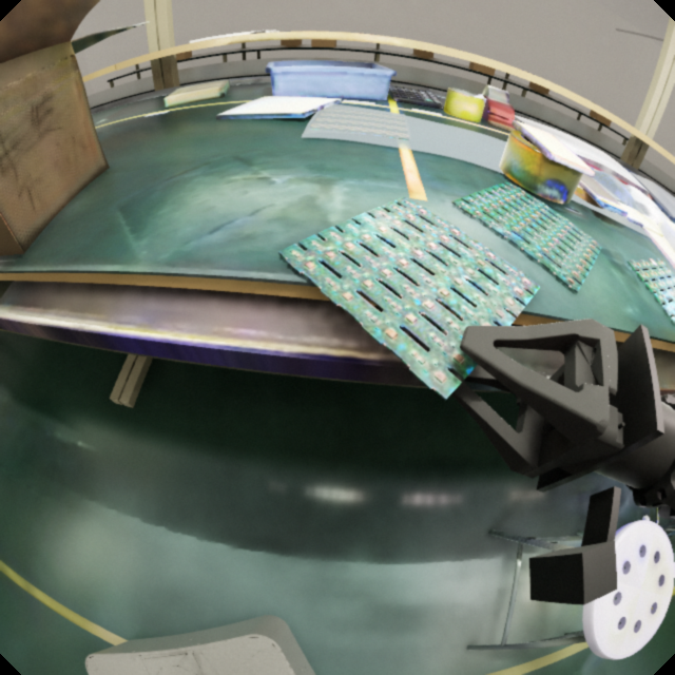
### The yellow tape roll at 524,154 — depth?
28.5 cm.

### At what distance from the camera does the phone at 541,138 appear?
28.6 cm.

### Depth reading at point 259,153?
31.4 cm.

